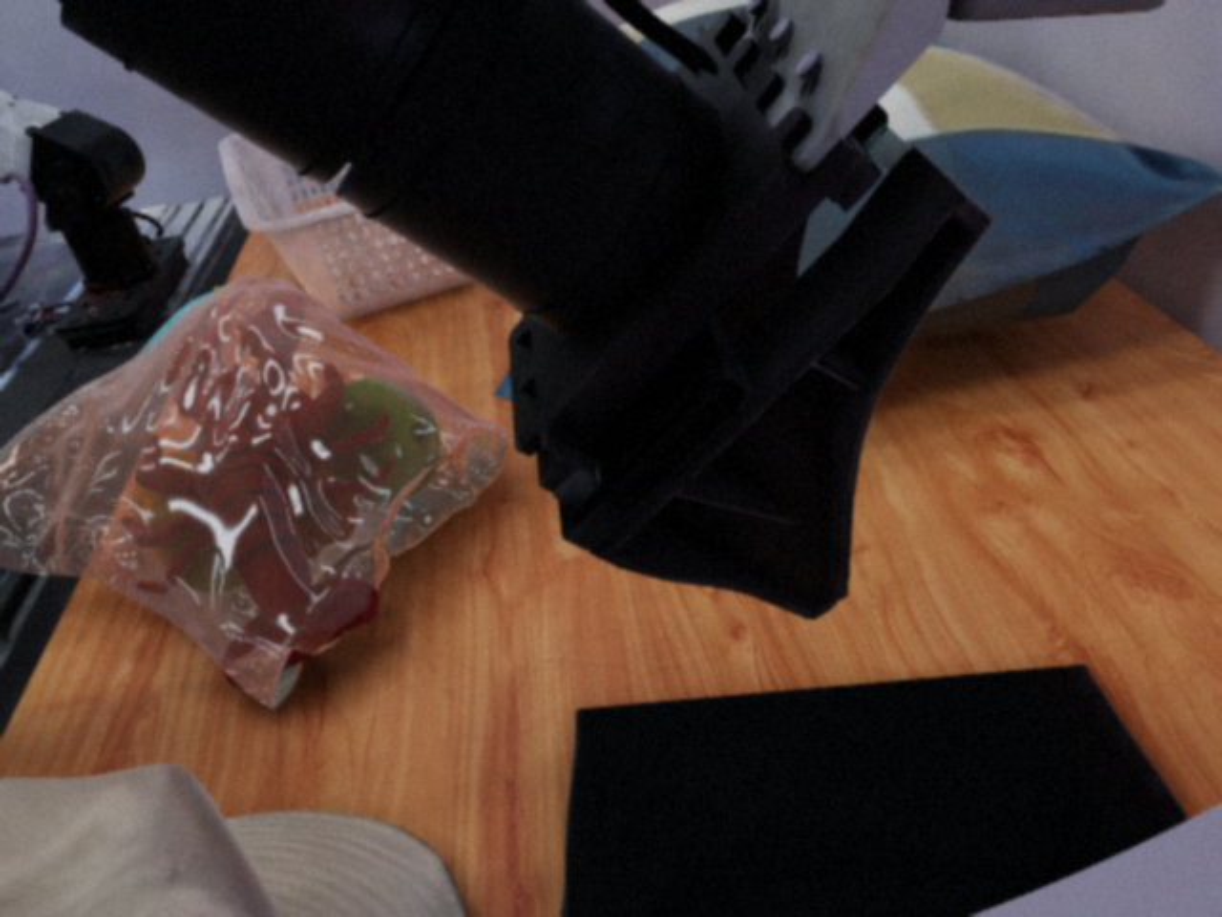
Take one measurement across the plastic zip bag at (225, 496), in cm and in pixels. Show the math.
True size ≈ 19.1 cm
Edges: (150, 609), (341, 324)
Size in the image = √((341 − 150)² + (609 − 324)²) = 343 px
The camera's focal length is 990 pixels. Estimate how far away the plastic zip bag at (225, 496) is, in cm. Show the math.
Depth = focal length × true size / size in the image = 990 × 19.1 / 343 = 55.1 cm
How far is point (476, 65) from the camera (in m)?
0.16
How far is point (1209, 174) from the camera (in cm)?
56.7
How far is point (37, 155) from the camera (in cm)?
84.5
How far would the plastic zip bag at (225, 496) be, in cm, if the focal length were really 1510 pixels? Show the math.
Depth = focal length × true size / size in the image = 1510 × 19.1 / 343 = 84.1 cm
